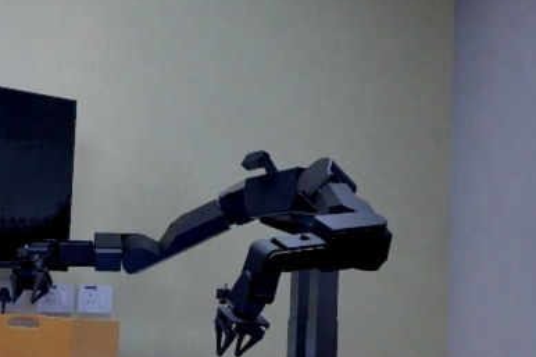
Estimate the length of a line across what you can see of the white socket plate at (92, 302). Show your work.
Physical size ≈ 11.1 cm
Opposite edges: (78, 299), (112, 299)
Size in the image = 112 - 78 = 34 px
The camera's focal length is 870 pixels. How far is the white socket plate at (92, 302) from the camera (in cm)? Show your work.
Distance = focal length · physical size / size in the image = 870 · 11.1 / 34 = 284.0 cm
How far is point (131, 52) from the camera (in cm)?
286.8
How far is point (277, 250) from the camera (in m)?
1.74
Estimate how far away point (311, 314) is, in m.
2.40
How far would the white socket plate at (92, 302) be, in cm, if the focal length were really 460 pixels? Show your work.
Distance = focal length · physical size / size in the image = 460 · 11.1 / 34 = 150.2 cm
